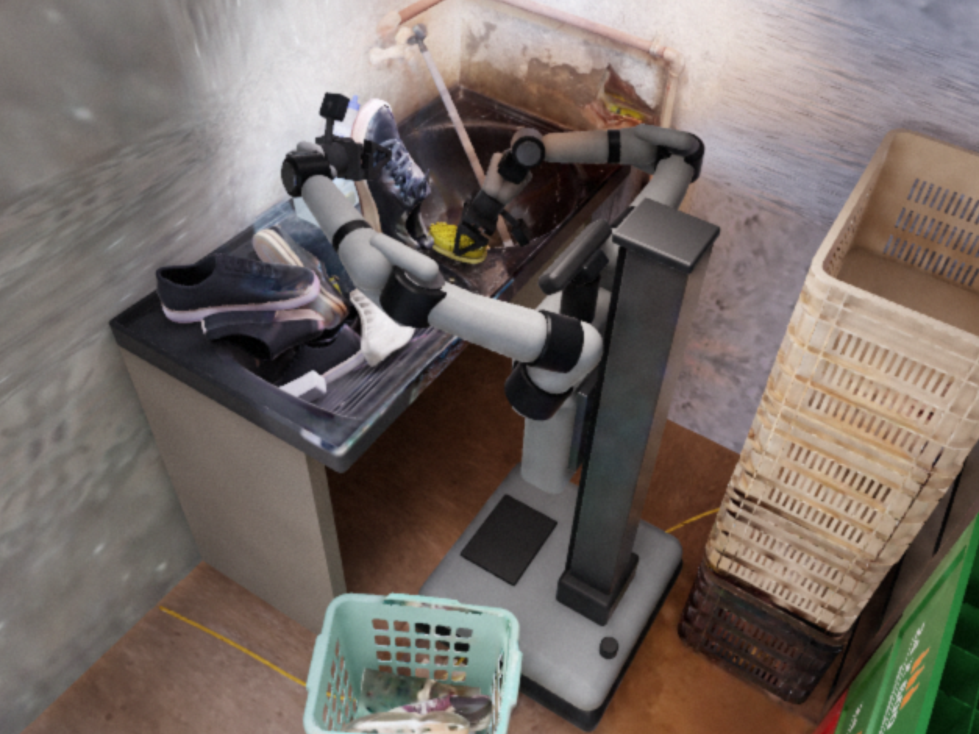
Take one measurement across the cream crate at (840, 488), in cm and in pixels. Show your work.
Physical span ≈ 34.5 cm
Edge pixels: (743, 445), (928, 515)
Apparent span = sqrt((928 - 743)^2 + (515 - 445)^2) = 198 px
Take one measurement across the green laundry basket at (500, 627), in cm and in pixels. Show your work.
Physical span ≈ 37.6 cm
Edge pixels: (306, 684), (516, 704)
Apparent span = sqrt((516 - 306)^2 + (704 - 684)^2) = 211 px
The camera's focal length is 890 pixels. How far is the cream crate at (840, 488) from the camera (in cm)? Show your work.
Distance from the camera = focal length * physical span / apparent span = 890 * 34.5 / 198 = 155.1 cm
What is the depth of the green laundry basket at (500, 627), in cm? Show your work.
Distance from the camera = focal length * physical span / apparent span = 890 * 37.6 / 211 = 158.6 cm
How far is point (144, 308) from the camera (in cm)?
164.4
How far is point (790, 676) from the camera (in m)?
2.011
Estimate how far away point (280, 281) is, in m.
1.651
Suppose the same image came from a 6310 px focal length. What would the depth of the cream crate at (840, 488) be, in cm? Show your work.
Distance from the camera = focal length * physical span / apparent span = 6310 * 34.5 / 198 = 1099.5 cm
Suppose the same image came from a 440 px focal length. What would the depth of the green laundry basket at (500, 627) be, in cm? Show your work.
Distance from the camera = focal length * physical span / apparent span = 440 * 37.6 / 211 = 78.4 cm
